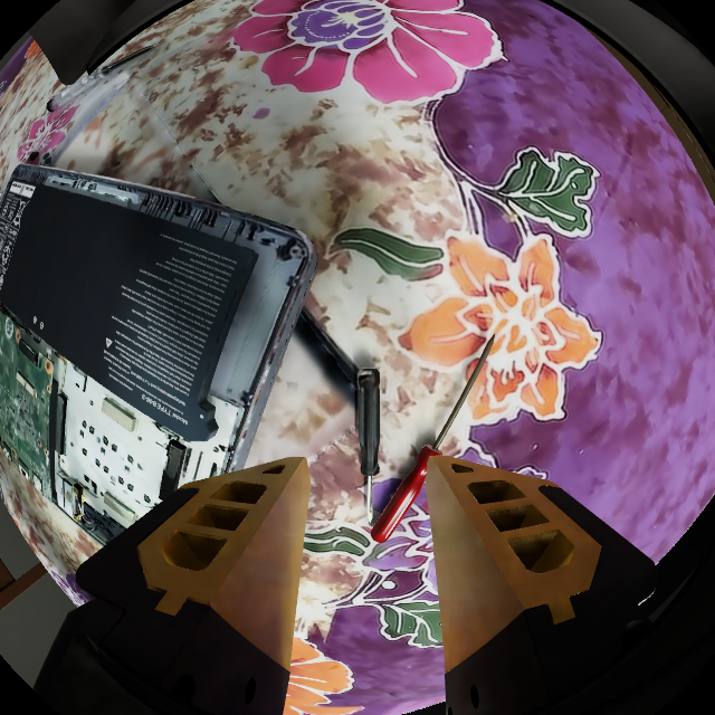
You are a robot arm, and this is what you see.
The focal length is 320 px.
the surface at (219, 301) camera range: 11.8 centimeters
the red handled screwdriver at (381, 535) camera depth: 14.3 centimeters
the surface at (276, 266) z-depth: 12.5 centimeters
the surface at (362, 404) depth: 14.0 centimeters
